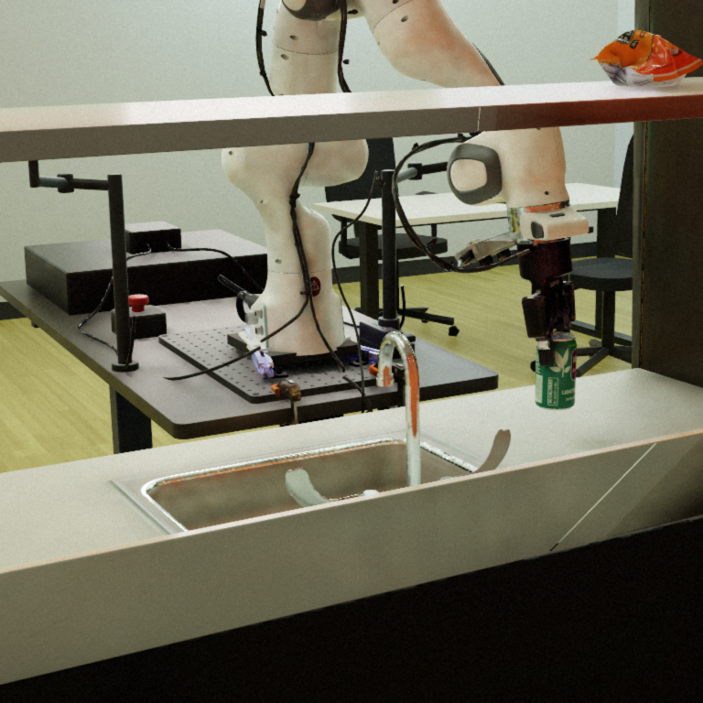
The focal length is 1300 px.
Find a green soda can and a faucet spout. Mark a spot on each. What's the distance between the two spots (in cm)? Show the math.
Green soda can: at (556, 375), depth ≈ 182.7 cm
Faucet spout: at (415, 425), depth ≈ 147.2 cm
Gap in the image plane ≈ 22.2 cm
Depth gap = 182.7 - 147.2 = 35.5 cm
Total distance = √(gap in the image plane² + depth gap²) = √(22.2² + 35.5²) = 41.9 cm
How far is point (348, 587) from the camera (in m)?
1.359
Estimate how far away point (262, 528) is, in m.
1.296
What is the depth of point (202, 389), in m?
2.180
